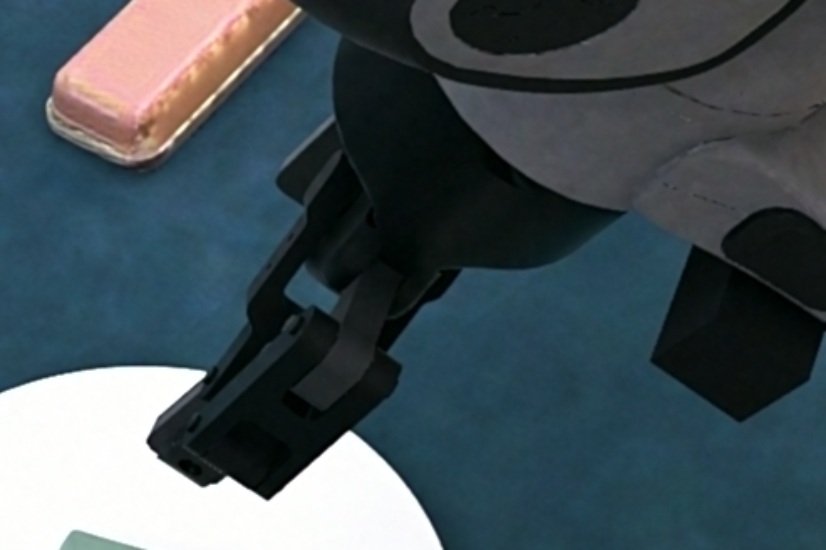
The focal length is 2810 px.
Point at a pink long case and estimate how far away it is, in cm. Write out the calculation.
Pixel: (139, 54)
Endpoints: (133, 0), (219, 88)
Size in the image = sqrt((219 - 133)^2 + (88 - 0)^2) = 123 px
Real size ≈ 4.7 cm
Depth = focal length * real size / size in the image = 2810 * 4.7 / 123 = 107.4 cm
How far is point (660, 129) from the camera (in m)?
0.561
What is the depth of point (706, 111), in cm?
55.4
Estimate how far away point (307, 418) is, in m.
0.634
